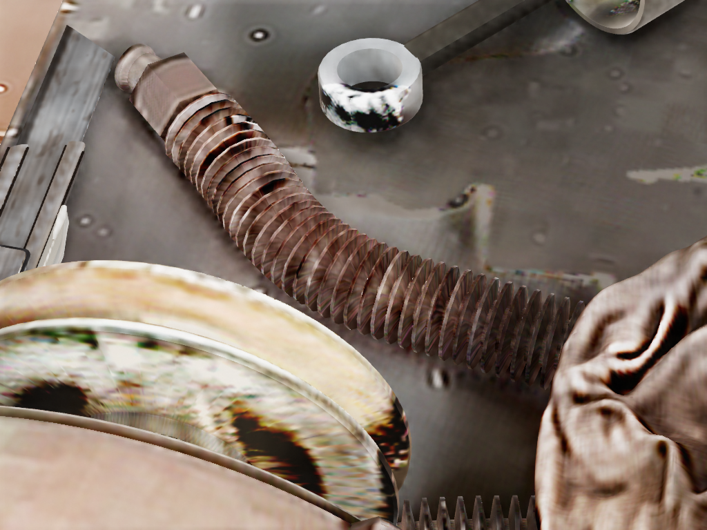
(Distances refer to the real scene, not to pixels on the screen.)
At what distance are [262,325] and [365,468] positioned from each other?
0.123 ft

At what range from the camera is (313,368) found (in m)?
0.461

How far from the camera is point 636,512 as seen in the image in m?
0.497

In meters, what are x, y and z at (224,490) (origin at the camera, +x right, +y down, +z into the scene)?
(-0.022, 0.038, 0.384)

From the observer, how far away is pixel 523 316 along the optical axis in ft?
1.930

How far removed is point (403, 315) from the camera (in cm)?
59.5

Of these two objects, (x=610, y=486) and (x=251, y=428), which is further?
(x=610, y=486)

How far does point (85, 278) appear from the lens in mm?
455

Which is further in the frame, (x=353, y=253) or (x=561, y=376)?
(x=353, y=253)

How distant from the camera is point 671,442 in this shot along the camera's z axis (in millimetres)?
496

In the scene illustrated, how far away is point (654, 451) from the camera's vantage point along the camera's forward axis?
49.8cm

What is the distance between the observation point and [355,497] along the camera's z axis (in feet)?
1.552

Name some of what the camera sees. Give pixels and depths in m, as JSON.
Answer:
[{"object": "silver piston", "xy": [342, 70], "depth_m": 0.656}, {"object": "rusty ribbed tube", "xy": [280, 204], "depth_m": 0.614}]

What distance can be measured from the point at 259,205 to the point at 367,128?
4.8 cm

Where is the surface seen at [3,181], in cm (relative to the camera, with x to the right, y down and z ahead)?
(-9.9, -2.4, 63.7)

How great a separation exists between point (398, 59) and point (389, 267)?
81 mm

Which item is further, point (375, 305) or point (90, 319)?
point (375, 305)

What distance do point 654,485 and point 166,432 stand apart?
11.2cm
